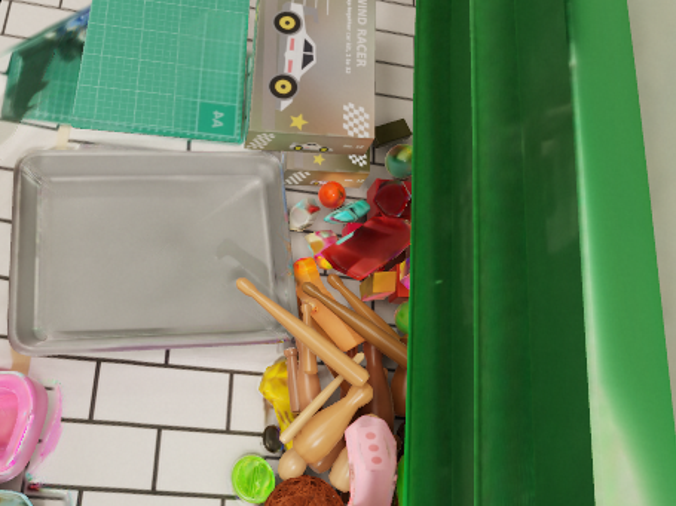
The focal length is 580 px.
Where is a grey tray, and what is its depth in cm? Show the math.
Position in the image: (146, 248)
Edge pixels: (10, 253), (292, 253)
Size in the image = 292 - 10 = 282 px
Actual size ~ 32.6 cm
Distance from the camera = focal length * actual size / size in the image = 580 * 32.6 / 282 = 67.0 cm
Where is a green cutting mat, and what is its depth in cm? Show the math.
Position in the image: (177, 69)
Edge pixels: (84, 37), (246, 51)
Size in the image = sqrt((246 - 84)**2 + (51 - 37)**2) = 163 px
Actual size ~ 22.0 cm
Distance from the camera = focal length * actual size / size in the image = 580 * 22.0 / 163 = 78.3 cm
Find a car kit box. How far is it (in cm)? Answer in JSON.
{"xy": [315, 144], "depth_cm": 72.7}
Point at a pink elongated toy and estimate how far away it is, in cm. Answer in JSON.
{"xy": [378, 448], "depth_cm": 62.1}
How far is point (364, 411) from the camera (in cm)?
66.5
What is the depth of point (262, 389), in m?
0.674
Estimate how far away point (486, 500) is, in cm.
40.3
